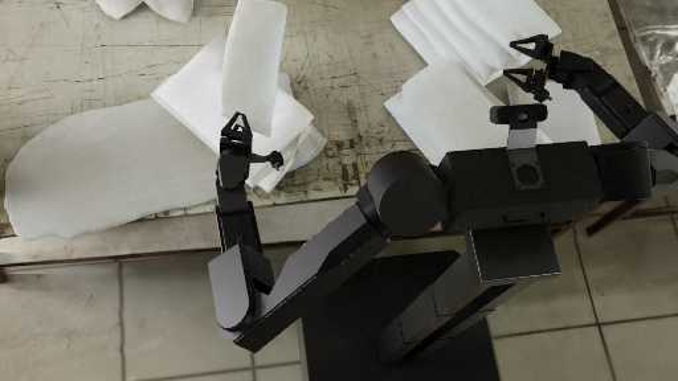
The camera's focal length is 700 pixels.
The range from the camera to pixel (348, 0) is 2.1 metres.
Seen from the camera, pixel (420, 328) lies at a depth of 1.7 metres.
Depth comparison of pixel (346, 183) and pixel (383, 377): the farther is pixel (383, 377).
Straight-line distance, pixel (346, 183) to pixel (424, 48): 0.5 metres.
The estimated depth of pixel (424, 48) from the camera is 2.0 metres.
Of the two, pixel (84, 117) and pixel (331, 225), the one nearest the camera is pixel (331, 225).
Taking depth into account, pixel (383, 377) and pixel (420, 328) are 0.5 metres apart.
